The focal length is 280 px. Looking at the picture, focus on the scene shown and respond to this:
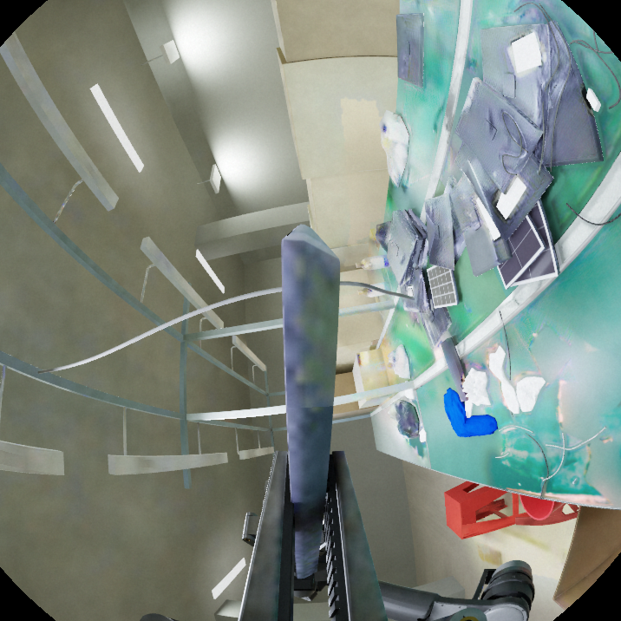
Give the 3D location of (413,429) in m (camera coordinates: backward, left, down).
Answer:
(-1.255, -0.527, 0.609)

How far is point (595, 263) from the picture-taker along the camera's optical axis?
24.0 cm

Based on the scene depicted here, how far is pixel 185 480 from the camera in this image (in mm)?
1119

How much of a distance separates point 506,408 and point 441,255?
45.2cm

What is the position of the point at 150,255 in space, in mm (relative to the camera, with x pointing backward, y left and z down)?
(-1093, 728, -250)

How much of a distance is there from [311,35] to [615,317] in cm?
166.5

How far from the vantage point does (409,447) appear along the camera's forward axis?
144.2 centimetres

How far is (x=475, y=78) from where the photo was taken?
1.053 ft

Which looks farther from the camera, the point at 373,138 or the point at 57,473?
the point at 373,138

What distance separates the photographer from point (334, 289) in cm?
5.3

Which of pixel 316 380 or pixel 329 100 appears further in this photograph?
pixel 329 100

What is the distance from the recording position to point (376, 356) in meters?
1.95

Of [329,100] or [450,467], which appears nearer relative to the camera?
[450,467]

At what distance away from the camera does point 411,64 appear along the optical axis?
535mm

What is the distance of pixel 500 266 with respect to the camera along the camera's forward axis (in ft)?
1.53

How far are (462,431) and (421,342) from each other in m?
0.46

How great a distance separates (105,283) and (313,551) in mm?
1141
